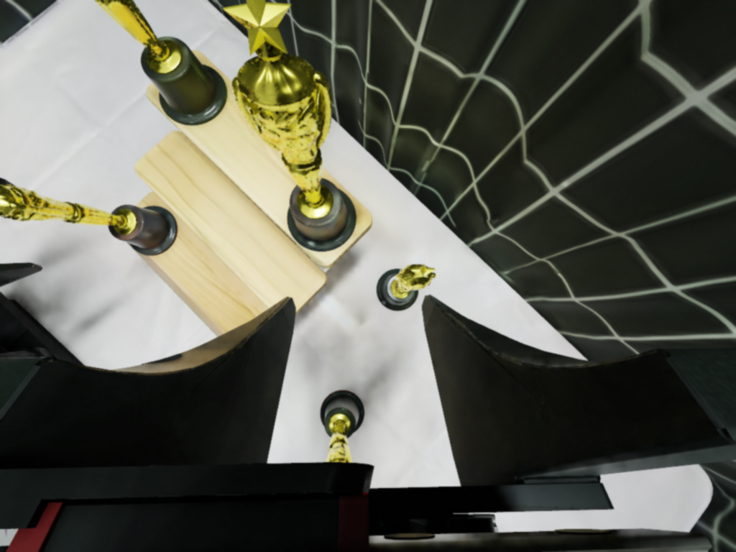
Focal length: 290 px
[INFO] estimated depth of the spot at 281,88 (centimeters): 9
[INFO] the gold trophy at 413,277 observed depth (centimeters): 22
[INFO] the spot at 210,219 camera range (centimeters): 25
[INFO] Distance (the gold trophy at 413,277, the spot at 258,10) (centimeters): 17
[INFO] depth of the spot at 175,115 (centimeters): 21
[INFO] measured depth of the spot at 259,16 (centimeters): 7
